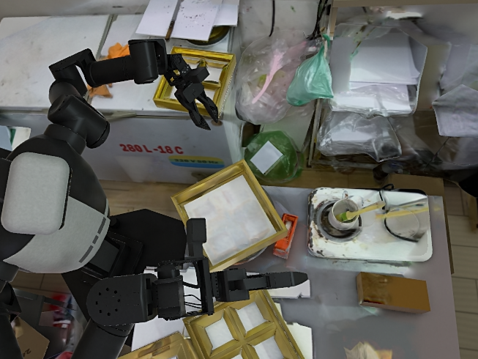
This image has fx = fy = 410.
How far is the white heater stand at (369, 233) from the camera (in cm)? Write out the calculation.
Real size ≈ 22.8 cm
Edge pixels: (369, 259), (370, 188)
Apparent size = sqrt((370 - 369)^2 + (259 - 188)^2) = 71 px
Distance = focal length * real size / apparent size = 410 * 22.8 / 71 = 131.7 cm
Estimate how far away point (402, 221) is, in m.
1.247
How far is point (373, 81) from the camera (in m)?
1.610
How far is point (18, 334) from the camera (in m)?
1.583
